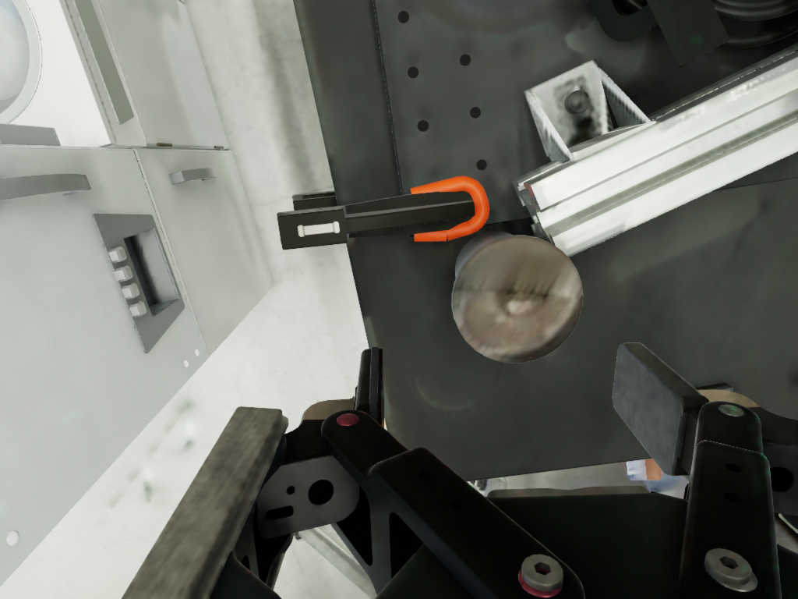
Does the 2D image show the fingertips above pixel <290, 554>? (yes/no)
Yes.

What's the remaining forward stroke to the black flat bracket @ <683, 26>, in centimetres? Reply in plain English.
For the fingertips to be even with the black flat bracket @ <683, 26>, the arm must advance 9.0 centimetres.

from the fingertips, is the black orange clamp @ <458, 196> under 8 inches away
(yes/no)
Yes.

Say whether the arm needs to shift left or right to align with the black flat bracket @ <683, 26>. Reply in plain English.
In this image, the black flat bracket @ <683, 26> sits on the gripper's right.

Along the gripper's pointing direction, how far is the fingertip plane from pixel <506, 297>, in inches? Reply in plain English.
Looking down the gripper's axis, the fingertips are behind pixel <506, 297> by 2.7 inches.

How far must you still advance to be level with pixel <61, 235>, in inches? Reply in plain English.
The approach-axis offset between the TCP and pixel <61, 235> is 11.0 inches.

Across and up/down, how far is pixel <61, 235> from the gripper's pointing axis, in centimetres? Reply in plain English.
The in-plane displacement from the gripper axis to pixel <61, 235> amounts to 29.4 centimetres to the left and 1.8 centimetres down.

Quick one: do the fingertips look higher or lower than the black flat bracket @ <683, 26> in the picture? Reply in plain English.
The fingertips are lower in the picture.

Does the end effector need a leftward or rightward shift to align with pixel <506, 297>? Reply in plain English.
Relative to the end effector, pixel <506, 297> falls on the right.

